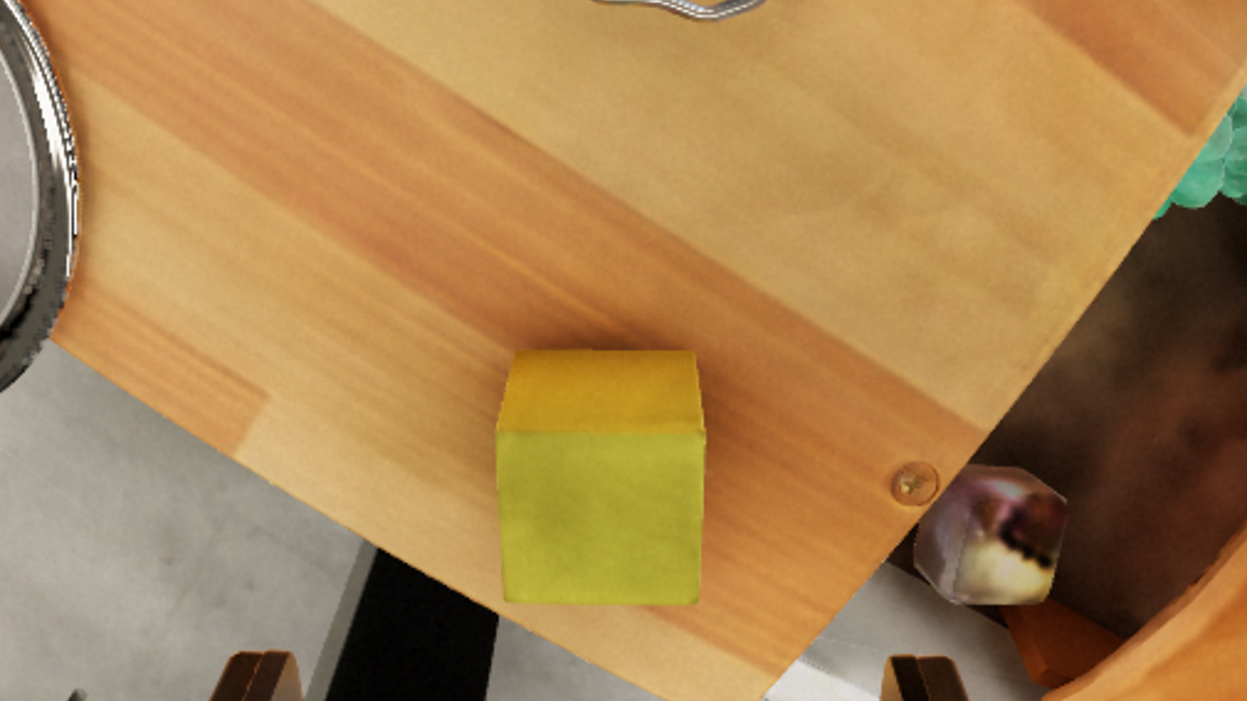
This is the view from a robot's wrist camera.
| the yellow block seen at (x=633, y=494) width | 0.029 meters |
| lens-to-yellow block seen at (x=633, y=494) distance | 0.161 meters |
